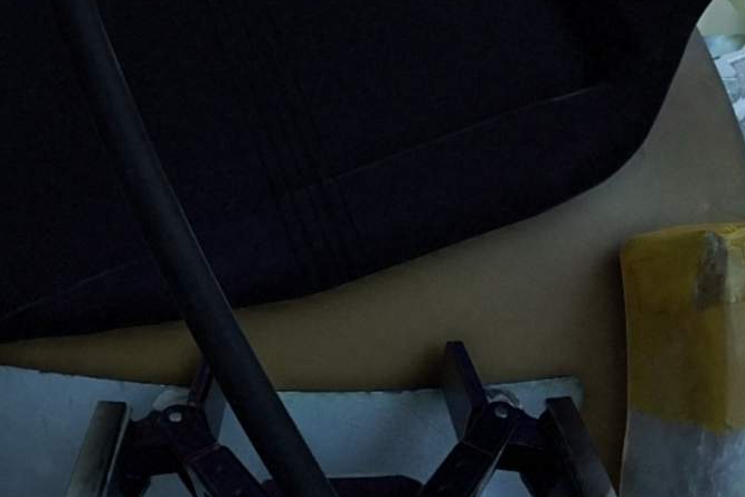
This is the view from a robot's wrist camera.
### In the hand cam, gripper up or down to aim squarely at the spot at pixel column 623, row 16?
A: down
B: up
B: up

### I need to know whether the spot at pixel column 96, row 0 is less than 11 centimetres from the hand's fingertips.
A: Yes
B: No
B: No

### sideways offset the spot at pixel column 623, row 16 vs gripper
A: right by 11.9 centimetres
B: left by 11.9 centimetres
A: right by 11.9 centimetres

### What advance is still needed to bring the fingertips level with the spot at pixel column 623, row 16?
1.4 centimetres

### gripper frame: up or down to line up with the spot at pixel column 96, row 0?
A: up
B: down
A: up

